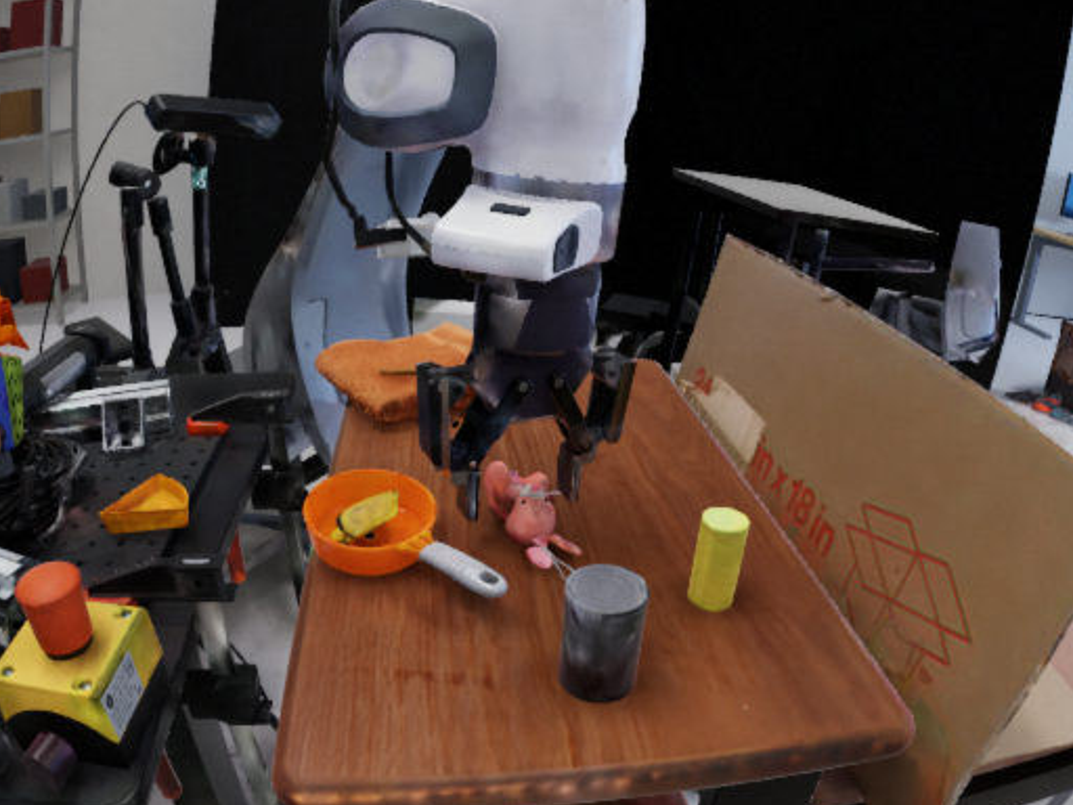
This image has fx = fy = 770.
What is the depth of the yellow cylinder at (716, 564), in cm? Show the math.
Real size ≈ 6.6 cm
Endpoints: (707, 609), (728, 507)
Size in the image = sqrt((728 - 707)^2 + (609 - 507)^2) = 104 px
Depth = focal length * real size / size in the image = 770 * 6.6 / 104 = 48.9 cm
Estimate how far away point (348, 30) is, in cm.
34.9
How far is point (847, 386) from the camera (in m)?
0.585
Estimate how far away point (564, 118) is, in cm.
36.3
